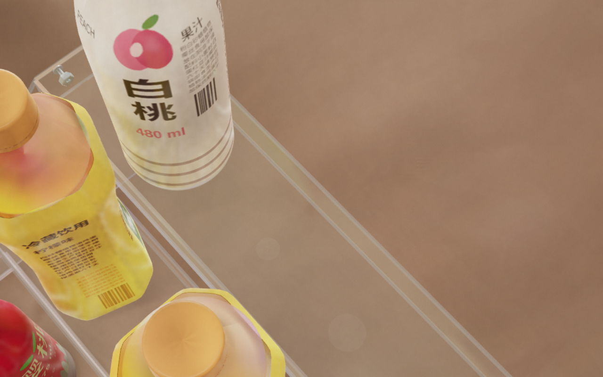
0.3 m — is the spot at pixel (92, 123) closer than that to the camera? Answer yes or no. No
Work out how far the bottle at (175, 129) is from the spot at pixel (375, 71). [meters] Digits only. 0.321
How far away from the viewer does the spot at pixel (375, 71) sit? [meters] Digits only. 0.671
Distance of the bottle at (175, 129) from the lens? [meters] Digits only. 0.380
So is the spot at pixel (222, 165) further from the camera than 0.2 m, would you say? Answer yes or no. Yes
depth of the spot at pixel (483, 68)
[meters] Digits only. 0.676
